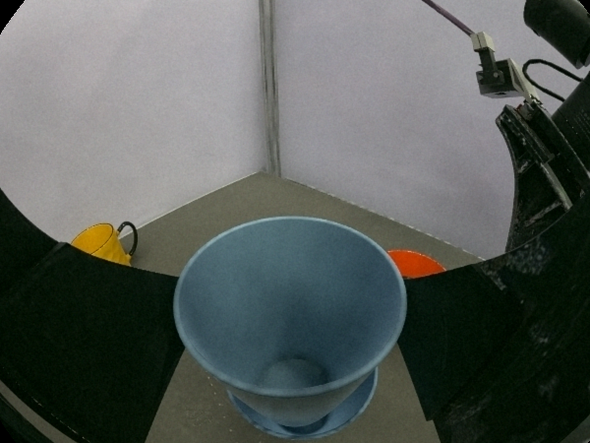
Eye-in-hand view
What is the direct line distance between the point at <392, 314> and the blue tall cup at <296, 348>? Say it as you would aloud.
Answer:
eleven centimetres
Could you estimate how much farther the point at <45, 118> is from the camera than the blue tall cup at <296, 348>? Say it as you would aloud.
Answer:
eight centimetres
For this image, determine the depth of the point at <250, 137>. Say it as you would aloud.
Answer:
sixty-two centimetres
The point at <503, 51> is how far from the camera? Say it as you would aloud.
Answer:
twenty-three centimetres
